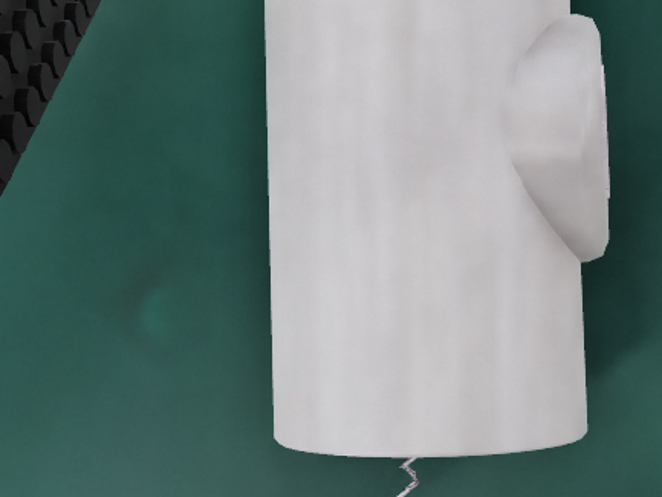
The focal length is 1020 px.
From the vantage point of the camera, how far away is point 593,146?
128mm

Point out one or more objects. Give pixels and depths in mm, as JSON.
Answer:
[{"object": "white tube", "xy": [375, 231], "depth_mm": 129}]

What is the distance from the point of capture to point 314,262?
5.26 inches

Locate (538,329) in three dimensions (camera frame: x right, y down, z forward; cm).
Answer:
(2.7, 1.0, 13.0)

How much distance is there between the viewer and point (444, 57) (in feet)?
0.422

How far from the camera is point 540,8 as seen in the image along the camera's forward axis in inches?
5.31

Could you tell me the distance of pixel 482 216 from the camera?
12.8cm

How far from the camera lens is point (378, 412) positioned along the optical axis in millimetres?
127

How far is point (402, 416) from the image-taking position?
0.126 metres

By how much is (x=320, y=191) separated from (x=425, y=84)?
1.9cm

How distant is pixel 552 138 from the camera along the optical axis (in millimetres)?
128

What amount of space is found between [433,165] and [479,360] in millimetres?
25

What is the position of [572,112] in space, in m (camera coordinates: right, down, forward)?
(0.031, -0.017, 0.127)

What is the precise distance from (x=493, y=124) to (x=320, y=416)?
0.143 ft
